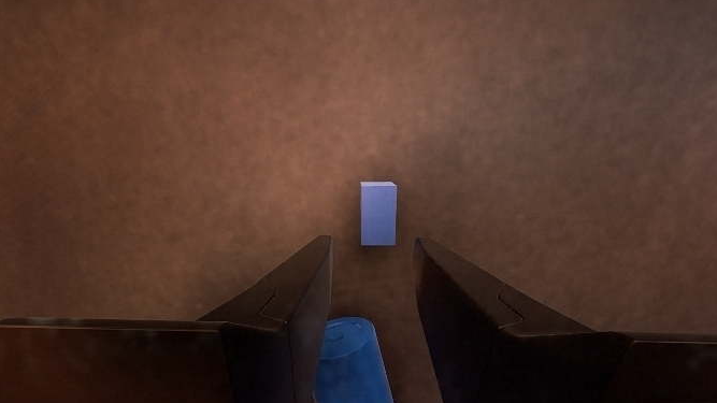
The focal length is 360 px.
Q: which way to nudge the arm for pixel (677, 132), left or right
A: right
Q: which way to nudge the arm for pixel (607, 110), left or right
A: right
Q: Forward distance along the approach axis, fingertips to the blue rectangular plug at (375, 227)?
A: around 0.8 in
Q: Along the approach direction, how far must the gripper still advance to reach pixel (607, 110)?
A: around 2.2 in
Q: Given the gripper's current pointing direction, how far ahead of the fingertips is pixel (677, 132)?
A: around 2.2 in
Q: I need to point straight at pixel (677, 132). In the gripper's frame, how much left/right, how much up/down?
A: right by 4.8 in, up by 1.0 in
